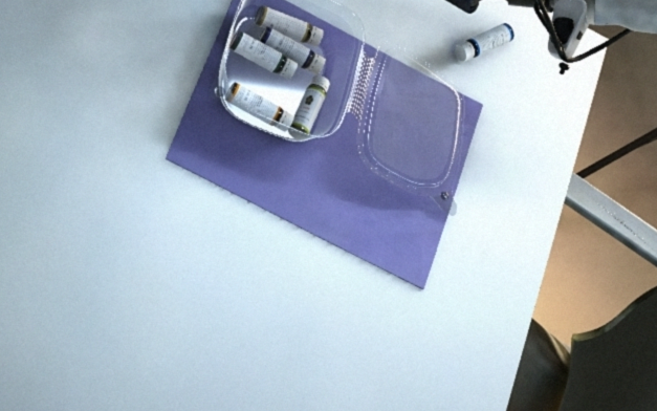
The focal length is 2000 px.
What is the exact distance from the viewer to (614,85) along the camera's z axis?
135.05 inches

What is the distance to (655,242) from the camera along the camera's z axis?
8.174 feet

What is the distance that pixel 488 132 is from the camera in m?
2.370

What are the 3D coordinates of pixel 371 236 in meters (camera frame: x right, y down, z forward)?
(0.048, 0.035, 2.252)

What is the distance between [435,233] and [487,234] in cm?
7.0

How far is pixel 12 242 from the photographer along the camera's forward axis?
207.9 cm

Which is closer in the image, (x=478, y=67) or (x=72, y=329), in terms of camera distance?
(x=72, y=329)

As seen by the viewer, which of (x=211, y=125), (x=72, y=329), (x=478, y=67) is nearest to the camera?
(x=72, y=329)

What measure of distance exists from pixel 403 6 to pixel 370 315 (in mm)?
398

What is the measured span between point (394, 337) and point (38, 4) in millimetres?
538

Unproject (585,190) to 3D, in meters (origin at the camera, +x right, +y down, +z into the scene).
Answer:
(0.320, -0.019, 2.498)

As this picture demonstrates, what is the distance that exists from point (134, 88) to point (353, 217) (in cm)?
28.6

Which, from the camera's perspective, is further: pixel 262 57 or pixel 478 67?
pixel 478 67

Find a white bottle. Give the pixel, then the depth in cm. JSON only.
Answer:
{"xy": [257, 53], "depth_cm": 224.9}

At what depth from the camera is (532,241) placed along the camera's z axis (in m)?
2.339

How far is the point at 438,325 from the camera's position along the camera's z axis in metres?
2.249

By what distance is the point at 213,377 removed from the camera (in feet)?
6.944

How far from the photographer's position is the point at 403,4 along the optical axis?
238.7 centimetres
